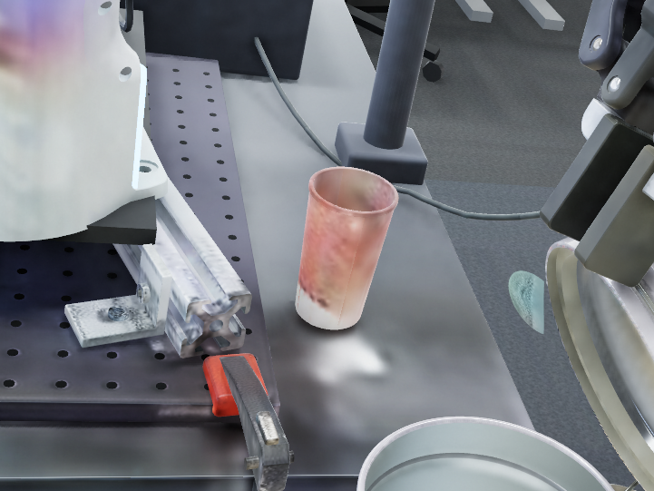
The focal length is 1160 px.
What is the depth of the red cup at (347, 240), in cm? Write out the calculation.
Real size ≈ 10.1 cm
Endpoints: (337, 329), (356, 168)
Size in the image = √((356 − 337)² + (329 − 168)²) = 162 px
Distance from the camera = focal length × real size / size in the image = 1160 × 10.1 / 162 = 72.3 cm
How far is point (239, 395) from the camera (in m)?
0.600
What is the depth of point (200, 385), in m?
0.629
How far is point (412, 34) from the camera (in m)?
0.869
